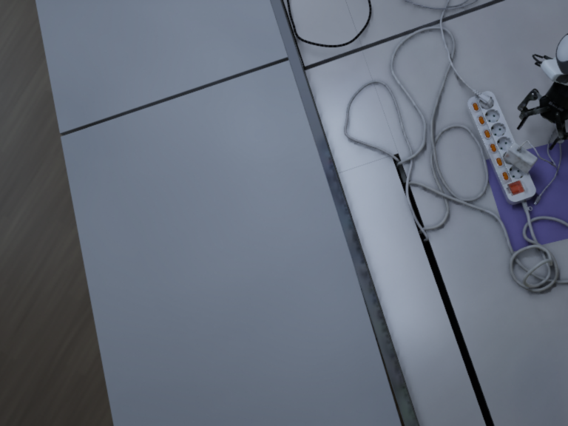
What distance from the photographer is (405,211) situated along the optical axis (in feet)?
6.02

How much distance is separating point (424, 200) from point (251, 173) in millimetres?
497

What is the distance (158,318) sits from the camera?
189.4 cm

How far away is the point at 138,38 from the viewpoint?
2.12 meters

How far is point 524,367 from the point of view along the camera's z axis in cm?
168.8

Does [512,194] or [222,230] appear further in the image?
[222,230]

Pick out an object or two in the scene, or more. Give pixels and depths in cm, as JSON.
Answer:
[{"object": "thick power cord", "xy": [434, 154], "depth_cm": 183.7}, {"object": "white power adapter", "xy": [526, 160], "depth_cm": 168.9}, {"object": "white power strip", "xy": [493, 127], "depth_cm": 181.9}]

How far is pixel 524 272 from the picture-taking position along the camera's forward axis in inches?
68.53

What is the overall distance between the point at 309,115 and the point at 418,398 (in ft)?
2.55

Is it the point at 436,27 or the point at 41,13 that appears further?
the point at 41,13

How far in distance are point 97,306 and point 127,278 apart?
0.390 ft

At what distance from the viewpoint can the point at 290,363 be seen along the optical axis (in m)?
1.80

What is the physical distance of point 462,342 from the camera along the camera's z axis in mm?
1846

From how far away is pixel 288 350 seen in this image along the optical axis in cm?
180.7

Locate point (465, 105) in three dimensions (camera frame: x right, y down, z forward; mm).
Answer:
(507, -300, 1871)

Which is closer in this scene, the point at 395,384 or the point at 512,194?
the point at 395,384

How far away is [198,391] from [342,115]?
87.4 cm

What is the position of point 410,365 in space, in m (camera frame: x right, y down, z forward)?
(0.329, 0.396, 1.740)
